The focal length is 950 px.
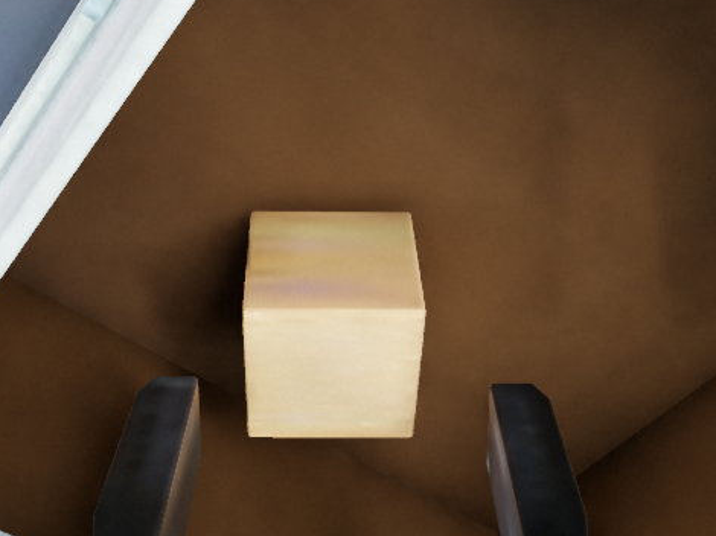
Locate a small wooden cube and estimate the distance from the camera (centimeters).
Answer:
(355, 363), 15.8 centimeters

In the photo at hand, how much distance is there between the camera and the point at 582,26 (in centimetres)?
15.6

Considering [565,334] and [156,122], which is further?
[565,334]

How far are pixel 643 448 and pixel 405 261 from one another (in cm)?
8.3

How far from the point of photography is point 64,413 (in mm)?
167

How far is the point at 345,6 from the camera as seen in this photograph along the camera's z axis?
152 millimetres

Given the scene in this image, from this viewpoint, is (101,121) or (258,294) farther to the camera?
(258,294)

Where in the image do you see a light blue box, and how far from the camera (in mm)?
(38, 93), 132 mm

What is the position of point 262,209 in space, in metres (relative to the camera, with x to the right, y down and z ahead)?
(-0.017, -0.011, 0.174)

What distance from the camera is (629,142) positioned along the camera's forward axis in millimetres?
169

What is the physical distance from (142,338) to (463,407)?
0.231 feet

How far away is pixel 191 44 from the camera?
0.15m

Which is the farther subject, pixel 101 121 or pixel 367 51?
pixel 367 51

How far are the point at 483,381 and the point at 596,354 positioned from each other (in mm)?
24

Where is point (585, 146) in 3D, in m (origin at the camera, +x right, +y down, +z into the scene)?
(0.040, -0.021, 0.169)

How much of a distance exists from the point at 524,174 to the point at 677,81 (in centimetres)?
2.9

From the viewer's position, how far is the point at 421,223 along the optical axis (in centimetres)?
17.8

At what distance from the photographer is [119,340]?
190 mm

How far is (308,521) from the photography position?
191 mm
